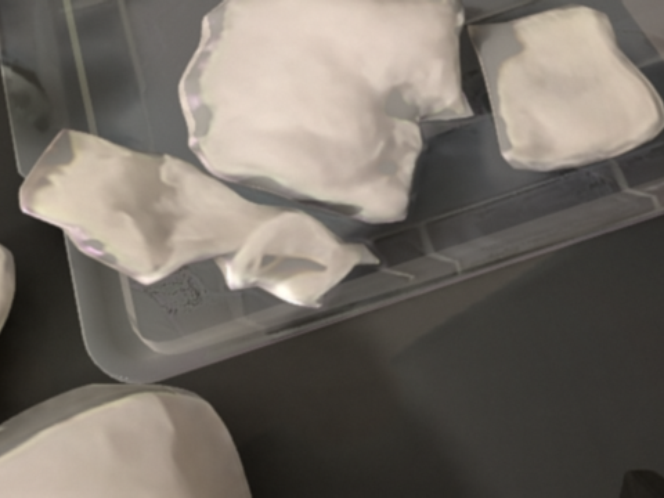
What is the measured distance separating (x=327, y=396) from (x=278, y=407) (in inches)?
0.75

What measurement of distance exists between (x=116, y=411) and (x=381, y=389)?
0.11 metres

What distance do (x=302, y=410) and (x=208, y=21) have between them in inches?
6.26

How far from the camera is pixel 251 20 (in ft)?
1.25

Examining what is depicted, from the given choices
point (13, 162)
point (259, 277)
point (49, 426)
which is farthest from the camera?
point (13, 162)

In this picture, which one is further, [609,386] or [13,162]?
[13,162]

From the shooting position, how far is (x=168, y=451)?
0.29 metres

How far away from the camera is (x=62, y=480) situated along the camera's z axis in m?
0.28

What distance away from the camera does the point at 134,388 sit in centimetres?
31.9

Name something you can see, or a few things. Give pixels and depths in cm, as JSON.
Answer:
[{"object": "cream-white square block", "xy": [581, 89], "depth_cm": 37.0}]

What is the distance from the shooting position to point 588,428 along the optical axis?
0.36 meters

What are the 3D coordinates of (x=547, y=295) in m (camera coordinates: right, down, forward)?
(0.084, 0.018, 0.379)

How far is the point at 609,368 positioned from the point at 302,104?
5.98 inches

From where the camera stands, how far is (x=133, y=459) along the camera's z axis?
285 mm

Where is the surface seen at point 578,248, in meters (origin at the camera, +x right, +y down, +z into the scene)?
(0.098, 0.000, 0.386)

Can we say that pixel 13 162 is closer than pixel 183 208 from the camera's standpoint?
No

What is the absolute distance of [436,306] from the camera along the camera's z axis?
38.1 cm

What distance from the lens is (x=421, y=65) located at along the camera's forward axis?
0.37 meters
